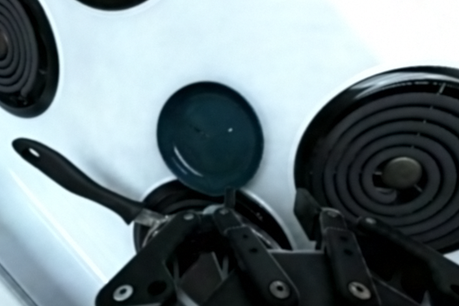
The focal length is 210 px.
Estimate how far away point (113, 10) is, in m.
0.240
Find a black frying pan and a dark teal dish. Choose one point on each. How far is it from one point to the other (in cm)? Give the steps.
Black frying pan: pixel (86, 188), depth ≈ 21.7 cm
Dark teal dish: pixel (196, 140), depth ≈ 25.3 cm
Gap in the image plane ≈ 11.7 cm
Depth gap = 25.3 - 21.7 = 3.6 cm
Straight-line distance = sqrt(gap in the image plane^2 + depth gap^2) = sqrt(11.7^2 + 3.6^2) = 12.2 cm
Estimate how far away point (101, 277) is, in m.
0.357
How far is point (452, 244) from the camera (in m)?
0.204
